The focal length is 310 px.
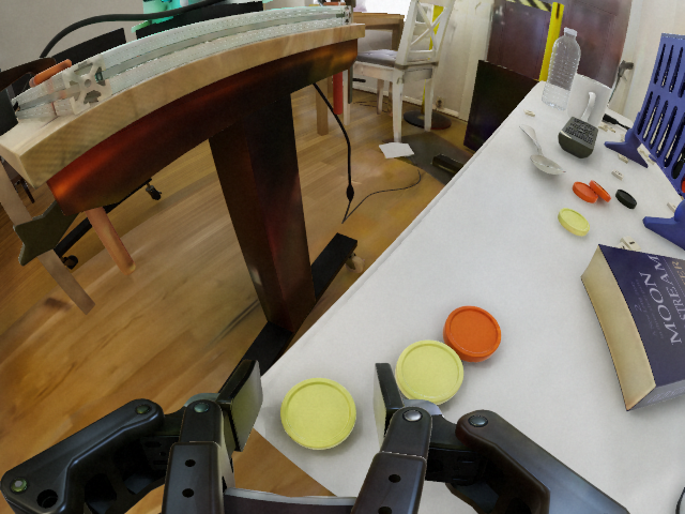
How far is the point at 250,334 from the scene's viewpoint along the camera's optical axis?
839 millimetres

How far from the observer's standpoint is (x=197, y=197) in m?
1.324

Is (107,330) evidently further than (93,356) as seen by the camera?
Yes

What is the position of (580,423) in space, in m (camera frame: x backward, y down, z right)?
(-0.110, 0.087, 0.124)

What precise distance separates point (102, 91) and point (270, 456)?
74.0 centimetres

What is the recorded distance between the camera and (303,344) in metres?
0.156

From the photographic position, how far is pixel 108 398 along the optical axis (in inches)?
25.74

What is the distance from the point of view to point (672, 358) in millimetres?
98

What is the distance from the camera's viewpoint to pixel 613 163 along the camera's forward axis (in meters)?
0.338

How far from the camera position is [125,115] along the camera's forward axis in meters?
0.190

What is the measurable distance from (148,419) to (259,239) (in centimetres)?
45.6

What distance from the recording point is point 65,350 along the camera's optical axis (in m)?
0.738

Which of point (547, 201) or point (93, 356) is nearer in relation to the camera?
point (547, 201)

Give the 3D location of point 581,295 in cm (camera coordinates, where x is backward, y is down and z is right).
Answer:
(-16.9, 2.6, 16.7)

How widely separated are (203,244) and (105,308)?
1.509 feet

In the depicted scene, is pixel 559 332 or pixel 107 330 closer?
pixel 559 332

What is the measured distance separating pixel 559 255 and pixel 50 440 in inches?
48.76

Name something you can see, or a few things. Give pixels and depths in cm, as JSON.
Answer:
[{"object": "yellow chip", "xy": [302, 418], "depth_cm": 12.0}, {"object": "blue gameboard", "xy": [678, 223], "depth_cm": 19.3}, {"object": "silver spoon", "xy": [536, 159], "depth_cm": 30.1}, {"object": "white mug", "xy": [581, 102], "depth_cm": 40.5}, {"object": "black remote control", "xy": [575, 132], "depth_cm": 33.7}, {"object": "clear plastic water bottle", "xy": [554, 82], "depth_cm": 47.3}]
